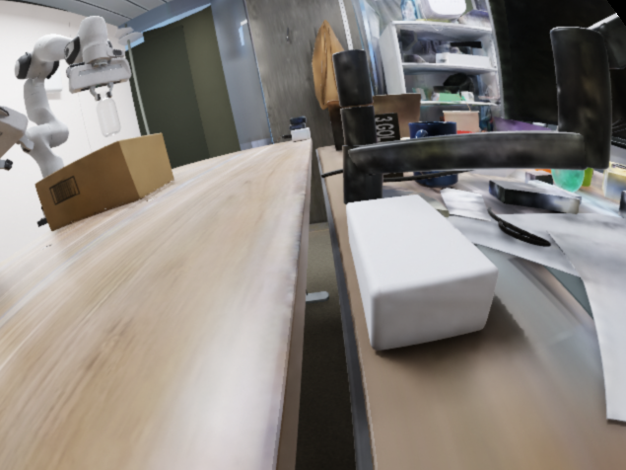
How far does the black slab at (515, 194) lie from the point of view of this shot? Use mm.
approx. 285 millimeters
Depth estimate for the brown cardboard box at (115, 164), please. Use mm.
approx. 449 millimeters
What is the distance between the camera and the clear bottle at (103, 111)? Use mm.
approx. 553 millimeters
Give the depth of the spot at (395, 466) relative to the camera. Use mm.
approx. 79 millimeters
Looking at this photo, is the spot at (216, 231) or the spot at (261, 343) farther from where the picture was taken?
the spot at (216, 231)
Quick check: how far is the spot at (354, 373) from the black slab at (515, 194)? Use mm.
approx. 310 millimeters
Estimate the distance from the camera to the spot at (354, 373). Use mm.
approx. 131 millimeters
